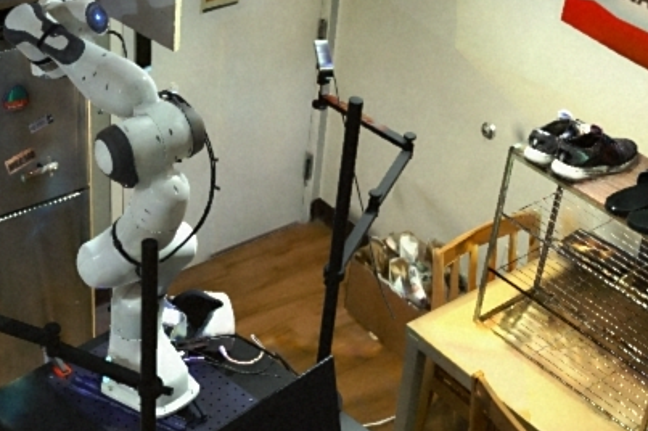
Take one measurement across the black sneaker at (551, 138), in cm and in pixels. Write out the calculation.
Real size: about 17.7 cm
Opposite edges: (527, 160), (574, 119)
Apparent size = sqrt((574 - 527)^2 + (160 - 119)^2) = 62 px
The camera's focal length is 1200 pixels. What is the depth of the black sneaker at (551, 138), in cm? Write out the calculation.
Depth = focal length * real size / apparent size = 1200 * 17.7 / 62 = 342.6 cm
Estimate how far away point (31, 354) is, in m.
3.516
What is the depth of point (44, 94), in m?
3.084
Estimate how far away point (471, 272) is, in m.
3.877
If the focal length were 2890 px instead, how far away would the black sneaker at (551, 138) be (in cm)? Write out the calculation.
Depth = focal length * real size / apparent size = 2890 * 17.7 / 62 = 825.0 cm
